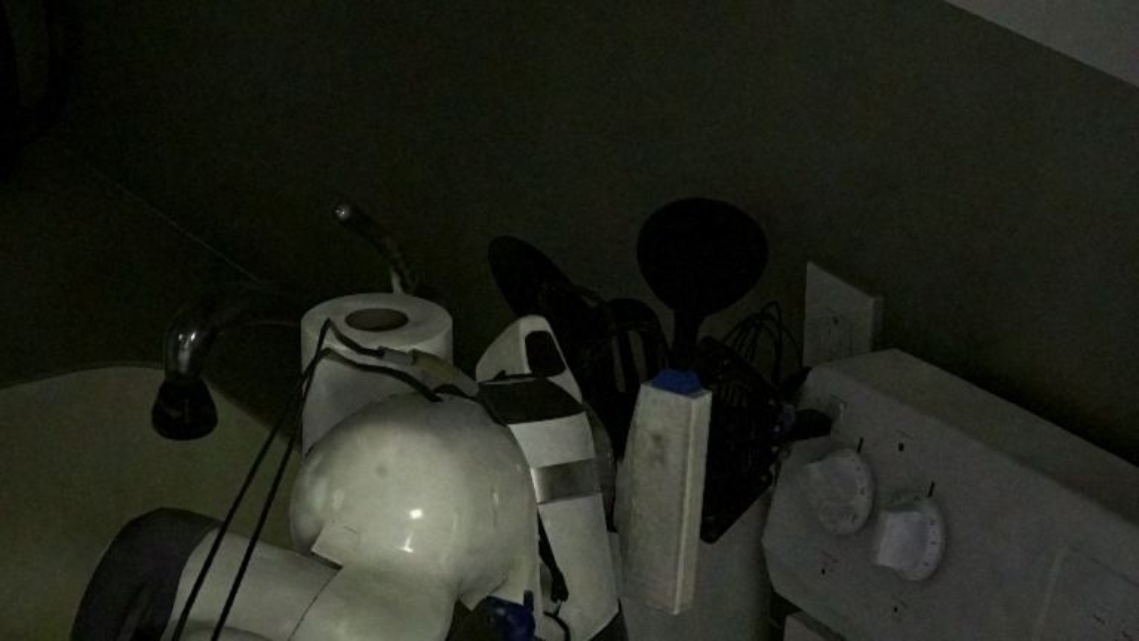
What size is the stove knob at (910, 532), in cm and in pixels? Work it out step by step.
True size: about 5.2 cm
Opposite edges: (899, 575), (921, 492)
Size in pixels = sqrt((921 - 899)^2 + (575 - 492)^2) = 86 px
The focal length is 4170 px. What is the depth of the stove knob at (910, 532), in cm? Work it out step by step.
Depth = focal length * true size / size in pixels = 4170 * 5.2 / 86 = 252.1 cm
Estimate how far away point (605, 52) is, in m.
2.877
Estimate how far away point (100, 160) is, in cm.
363.2
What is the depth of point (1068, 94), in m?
2.452
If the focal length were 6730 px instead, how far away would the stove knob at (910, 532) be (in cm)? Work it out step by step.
Depth = focal length * true size / size in pixels = 6730 * 5.2 / 86 = 406.9 cm
